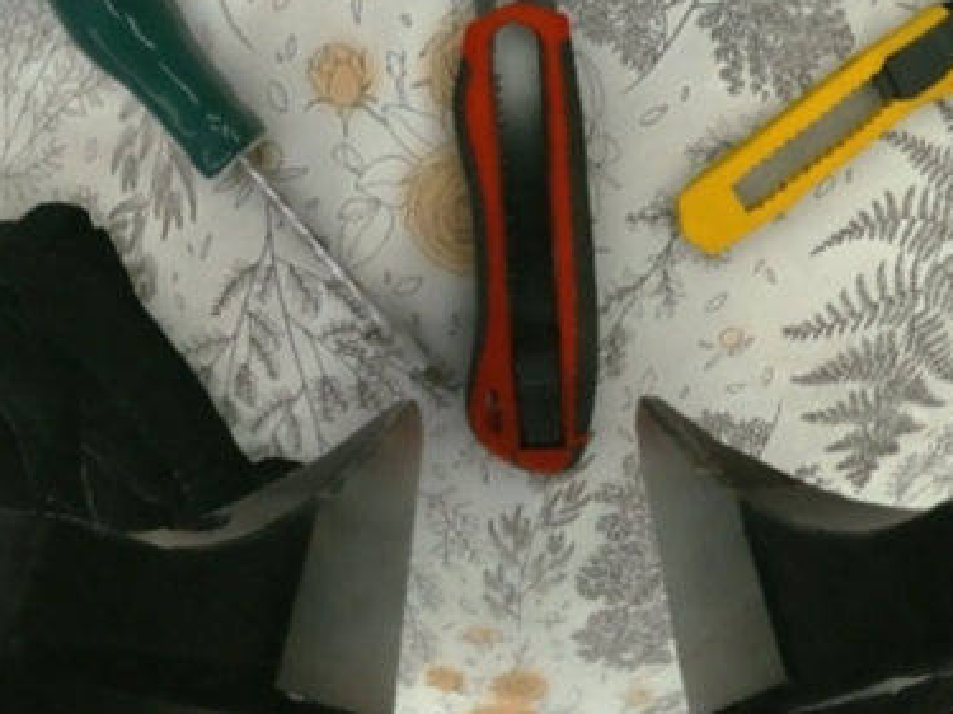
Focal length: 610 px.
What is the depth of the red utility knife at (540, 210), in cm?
16.6
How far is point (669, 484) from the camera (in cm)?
11.7
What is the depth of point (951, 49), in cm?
13.2
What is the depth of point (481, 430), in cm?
19.0
